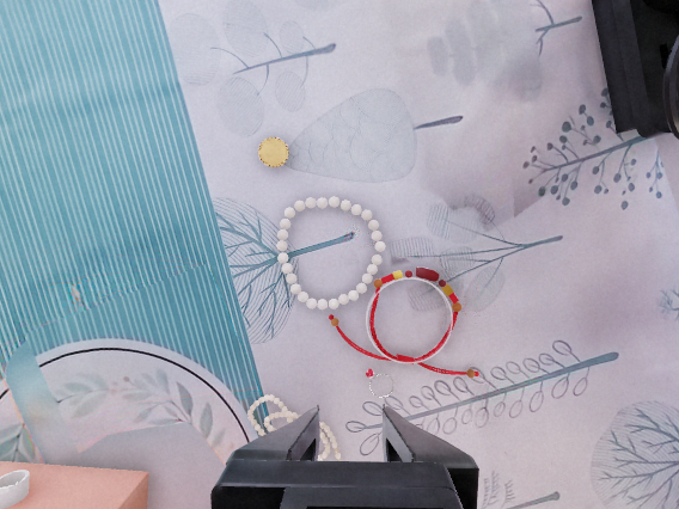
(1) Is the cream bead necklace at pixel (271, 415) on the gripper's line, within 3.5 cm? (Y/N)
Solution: N.
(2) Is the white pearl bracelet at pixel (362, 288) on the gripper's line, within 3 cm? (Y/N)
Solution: N.
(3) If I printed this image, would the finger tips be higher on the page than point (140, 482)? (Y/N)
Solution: Y.
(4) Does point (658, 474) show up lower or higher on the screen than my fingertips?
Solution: Lower.
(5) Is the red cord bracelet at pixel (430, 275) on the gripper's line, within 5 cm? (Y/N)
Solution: N.
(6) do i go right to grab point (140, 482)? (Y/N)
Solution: N.
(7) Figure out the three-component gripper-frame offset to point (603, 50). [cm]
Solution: Right: 17.1 cm, then up: 22.5 cm, then forward: 5.5 cm.
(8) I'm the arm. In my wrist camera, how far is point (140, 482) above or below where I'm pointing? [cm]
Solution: Down: 6.7 cm.
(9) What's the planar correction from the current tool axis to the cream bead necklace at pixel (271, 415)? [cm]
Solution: Left: 5.5 cm, then down: 2.6 cm.
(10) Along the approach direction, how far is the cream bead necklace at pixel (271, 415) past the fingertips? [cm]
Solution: 4.3 cm.
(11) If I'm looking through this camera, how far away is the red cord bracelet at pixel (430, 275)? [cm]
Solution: 19.6 cm.
